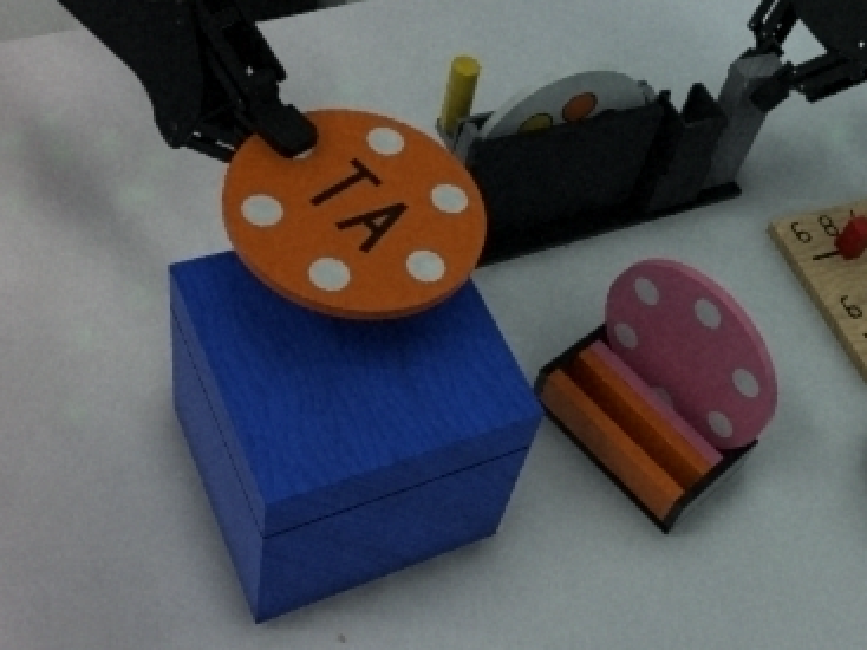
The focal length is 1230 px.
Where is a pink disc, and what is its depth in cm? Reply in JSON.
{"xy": [698, 365], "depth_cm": 60.0}
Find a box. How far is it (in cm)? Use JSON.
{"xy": [379, 445], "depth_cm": 47.4}
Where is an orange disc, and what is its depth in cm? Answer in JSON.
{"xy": [388, 230], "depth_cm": 48.8}
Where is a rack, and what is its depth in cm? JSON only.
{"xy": [598, 417], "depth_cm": 60.9}
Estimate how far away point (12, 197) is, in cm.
63.4
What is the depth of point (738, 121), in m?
0.713
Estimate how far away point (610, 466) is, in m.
0.616
